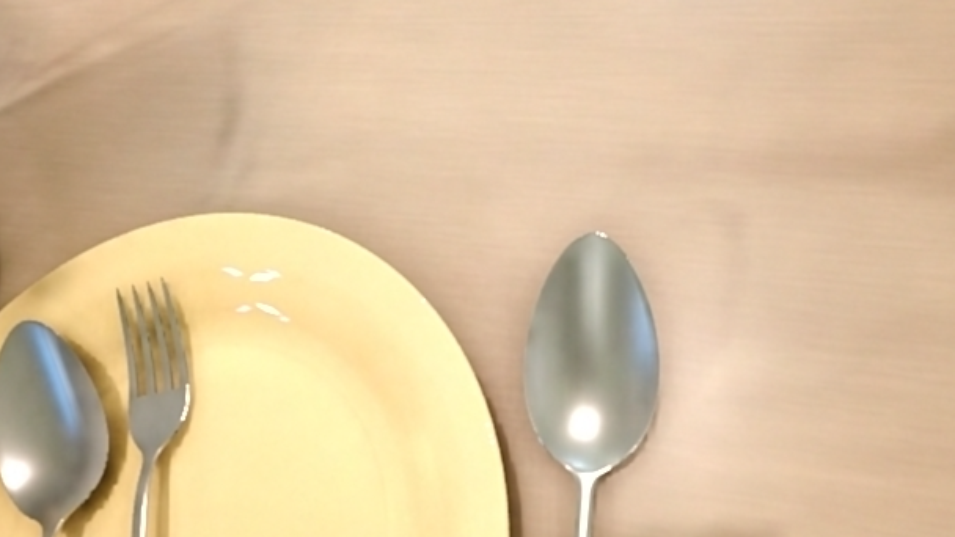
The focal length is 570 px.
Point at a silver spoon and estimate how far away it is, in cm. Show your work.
Location: (605, 314)
Edges: (529, 416), (651, 416)
Span in pixels = 651 − 529 = 122 px
Physical span ≈ 3.7 cm
Distance = focal length × physical span ÷ span in pixels = 570 × 3.7 ÷ 122 = 17.3 cm
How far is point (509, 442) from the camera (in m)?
0.184
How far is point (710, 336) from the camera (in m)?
0.182
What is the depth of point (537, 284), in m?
0.198
